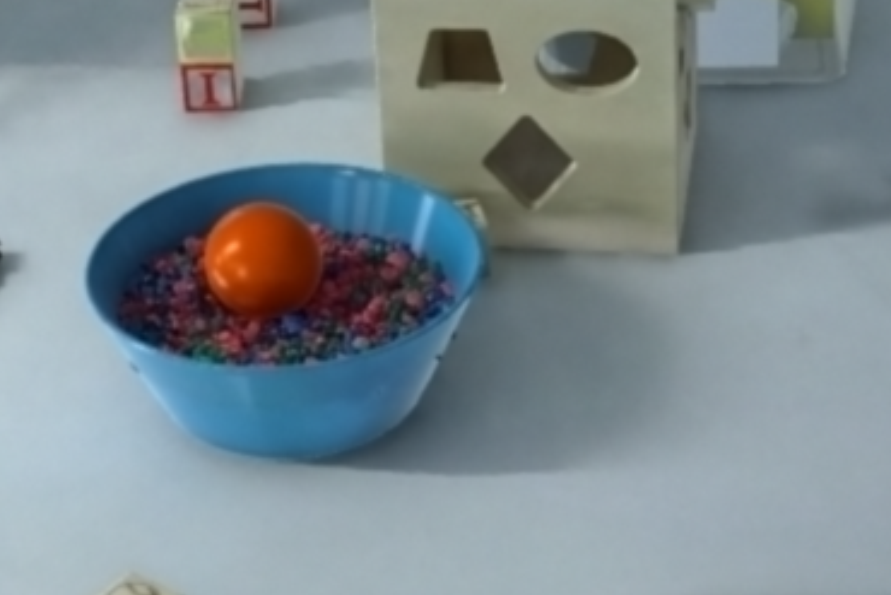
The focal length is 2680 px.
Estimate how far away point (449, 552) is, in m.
1.090
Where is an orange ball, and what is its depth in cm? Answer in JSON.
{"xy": [258, 251], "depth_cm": 117.3}
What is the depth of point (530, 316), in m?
1.242
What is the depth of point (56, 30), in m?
1.576
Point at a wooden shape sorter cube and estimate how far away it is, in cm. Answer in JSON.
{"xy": [434, 56], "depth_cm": 138.2}
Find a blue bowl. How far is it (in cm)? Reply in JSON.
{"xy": [215, 398], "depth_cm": 113.1}
